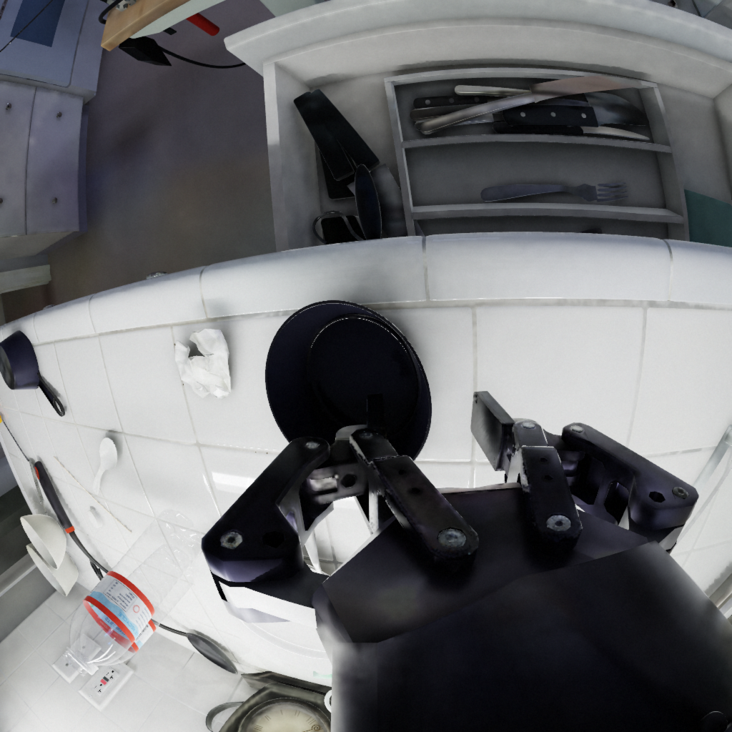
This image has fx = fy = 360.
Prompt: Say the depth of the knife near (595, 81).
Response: Approximately 0.229 meters

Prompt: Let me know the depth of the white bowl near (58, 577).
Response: Approximately 0.465 meters

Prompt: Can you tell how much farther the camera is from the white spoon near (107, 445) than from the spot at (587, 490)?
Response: Approximately 0.211 meters

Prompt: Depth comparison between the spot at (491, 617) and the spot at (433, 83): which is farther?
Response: The spot at (433, 83)

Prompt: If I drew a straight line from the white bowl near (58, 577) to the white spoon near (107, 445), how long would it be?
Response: Approximately 0.525 meters

